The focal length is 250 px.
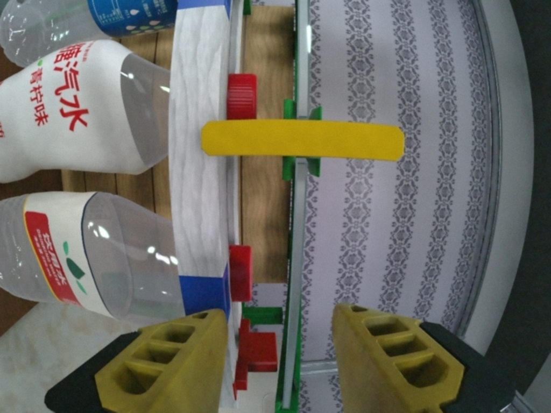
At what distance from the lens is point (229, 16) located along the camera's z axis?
0.08 metres

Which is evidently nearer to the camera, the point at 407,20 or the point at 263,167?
the point at 263,167

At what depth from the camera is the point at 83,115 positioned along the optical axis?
9.5 cm

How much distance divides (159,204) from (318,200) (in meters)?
0.40

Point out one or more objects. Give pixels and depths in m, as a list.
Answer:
- red block (265, 357): 0.134 m
- pane (304, 85): 0.073 m

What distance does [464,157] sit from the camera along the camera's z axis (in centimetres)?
57.2

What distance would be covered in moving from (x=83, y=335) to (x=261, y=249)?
0.28 m

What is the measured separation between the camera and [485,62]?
0.50 m

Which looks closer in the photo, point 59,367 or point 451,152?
point 59,367

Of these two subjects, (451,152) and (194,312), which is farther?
(451,152)

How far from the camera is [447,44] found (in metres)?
0.51

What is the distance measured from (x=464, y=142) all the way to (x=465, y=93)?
0.15 metres

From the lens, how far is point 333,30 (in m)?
0.50

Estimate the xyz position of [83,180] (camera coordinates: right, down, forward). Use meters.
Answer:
(-0.214, -0.029, 0.226)

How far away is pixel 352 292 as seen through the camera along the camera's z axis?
62.1 cm

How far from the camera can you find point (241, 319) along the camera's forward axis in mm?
170

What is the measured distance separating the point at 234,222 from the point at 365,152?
0.09m

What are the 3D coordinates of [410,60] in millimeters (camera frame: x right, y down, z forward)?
(348, -377, 517)
